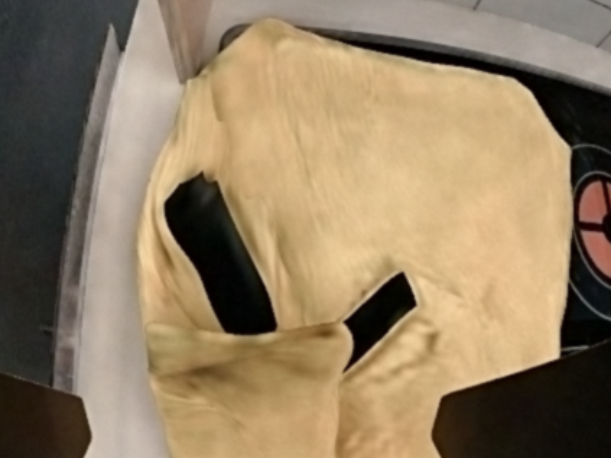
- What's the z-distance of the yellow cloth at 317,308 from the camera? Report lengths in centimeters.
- Its depth is about 14.3 centimeters.
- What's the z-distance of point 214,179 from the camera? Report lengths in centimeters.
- Its depth is about 14.7 centimeters.
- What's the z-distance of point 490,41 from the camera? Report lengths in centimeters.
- Its depth is about 20.8 centimeters.
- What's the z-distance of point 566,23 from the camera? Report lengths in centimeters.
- Its depth is about 21.2 centimeters.
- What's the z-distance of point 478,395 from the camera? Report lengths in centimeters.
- Its depth is about 6.6 centimeters.
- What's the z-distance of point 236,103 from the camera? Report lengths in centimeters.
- Its depth is about 16.6 centimeters.
